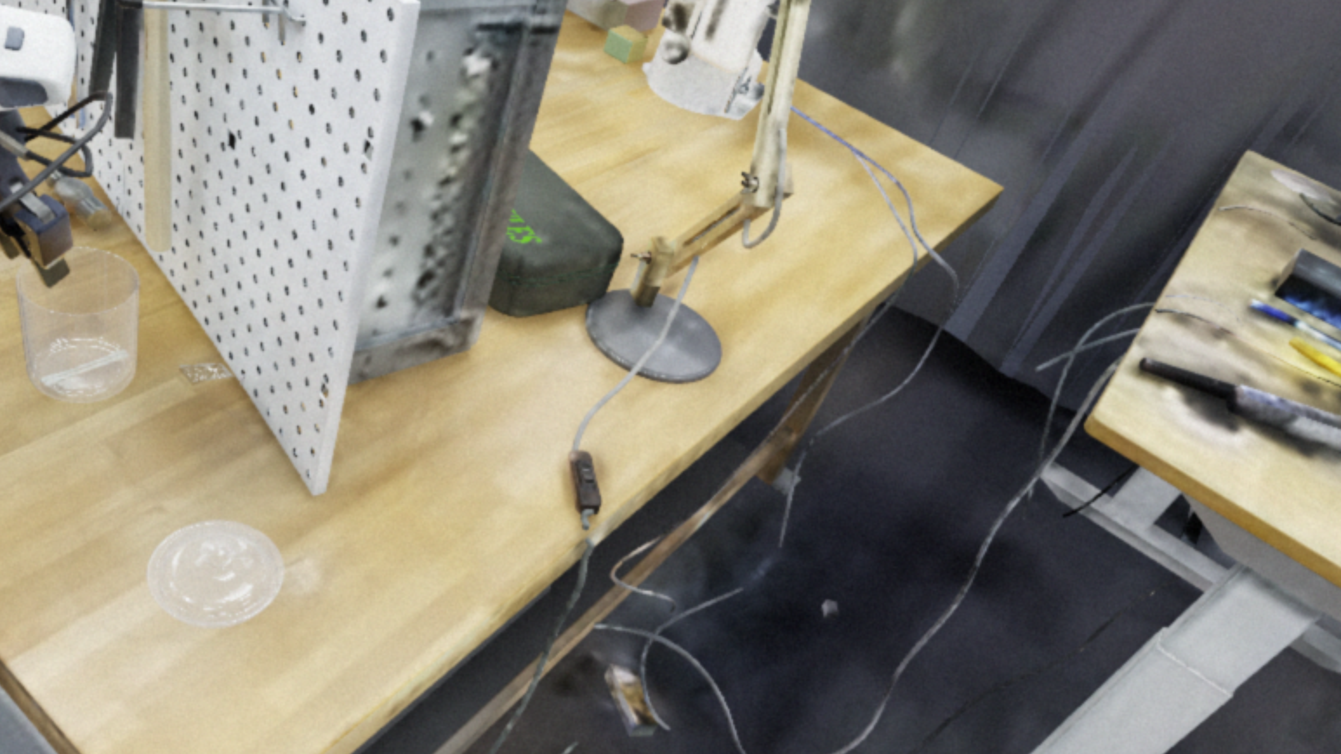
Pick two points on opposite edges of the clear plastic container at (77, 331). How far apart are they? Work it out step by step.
True size: about 12.6 cm
Edge pixels: (77, 247), (77, 403)
Apparent size = 403 - 247 = 156 px
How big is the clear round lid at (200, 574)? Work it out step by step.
True size: about 9.4 cm
Edge pixels: (145, 574), (284, 574)
Apparent size = 284 - 145 = 139 px
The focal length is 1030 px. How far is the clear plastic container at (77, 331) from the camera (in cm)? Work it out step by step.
Depth = focal length * true size / apparent size = 1030 * 12.6 / 156 = 83.2 cm
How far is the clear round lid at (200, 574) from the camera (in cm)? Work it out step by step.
Depth = focal length * true size / apparent size = 1030 * 9.4 / 139 = 69.7 cm
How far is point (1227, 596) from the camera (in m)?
1.094
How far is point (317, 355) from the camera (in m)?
0.762
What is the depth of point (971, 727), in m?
1.764
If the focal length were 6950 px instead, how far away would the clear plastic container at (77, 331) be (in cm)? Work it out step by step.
Depth = focal length * true size / apparent size = 6950 * 12.6 / 156 = 561.3 cm
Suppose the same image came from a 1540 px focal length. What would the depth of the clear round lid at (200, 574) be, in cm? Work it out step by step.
Depth = focal length * true size / apparent size = 1540 * 9.4 / 139 = 104.1 cm
